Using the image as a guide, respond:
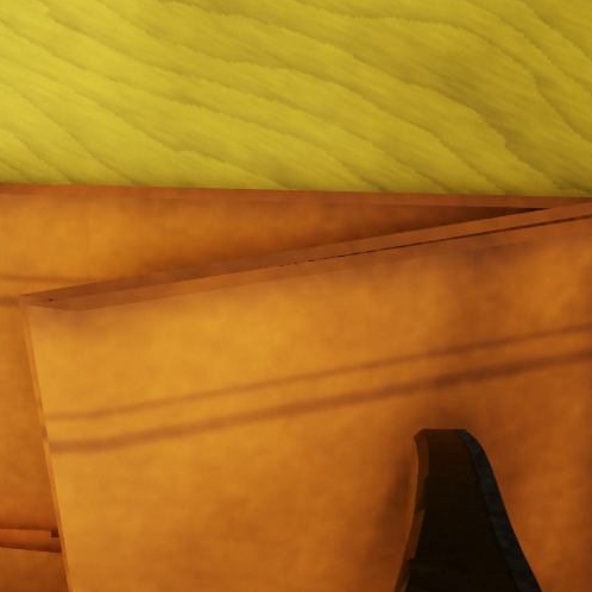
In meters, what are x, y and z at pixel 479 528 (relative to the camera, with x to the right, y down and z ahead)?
(0.017, 0.022, 0.088)

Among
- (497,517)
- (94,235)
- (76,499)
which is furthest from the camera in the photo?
(94,235)

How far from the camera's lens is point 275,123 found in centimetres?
13.6

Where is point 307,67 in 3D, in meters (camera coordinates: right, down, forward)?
(0.002, -0.033, 0.133)

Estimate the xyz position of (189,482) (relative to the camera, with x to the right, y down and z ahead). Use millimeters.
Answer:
(-14, 24, 121)

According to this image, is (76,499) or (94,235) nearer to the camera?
(76,499)

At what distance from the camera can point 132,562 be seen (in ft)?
0.40

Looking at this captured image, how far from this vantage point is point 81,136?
0.451 feet

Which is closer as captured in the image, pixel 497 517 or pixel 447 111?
pixel 497 517

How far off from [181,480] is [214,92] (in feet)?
0.18

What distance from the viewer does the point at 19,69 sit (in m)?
0.13

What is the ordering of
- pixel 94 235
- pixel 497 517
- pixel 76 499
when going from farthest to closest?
pixel 94 235
pixel 76 499
pixel 497 517

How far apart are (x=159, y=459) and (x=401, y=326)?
3.6 cm

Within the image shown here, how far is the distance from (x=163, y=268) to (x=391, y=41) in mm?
48

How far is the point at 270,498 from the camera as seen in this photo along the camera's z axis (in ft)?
0.41

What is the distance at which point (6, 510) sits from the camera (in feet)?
0.52

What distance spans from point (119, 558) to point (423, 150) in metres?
0.07

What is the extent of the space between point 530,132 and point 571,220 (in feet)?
0.05

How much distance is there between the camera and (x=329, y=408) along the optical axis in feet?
0.41

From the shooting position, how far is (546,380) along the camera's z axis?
0.13 meters

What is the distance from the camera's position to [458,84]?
0.13 metres

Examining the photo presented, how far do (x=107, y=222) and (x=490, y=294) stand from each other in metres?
0.06
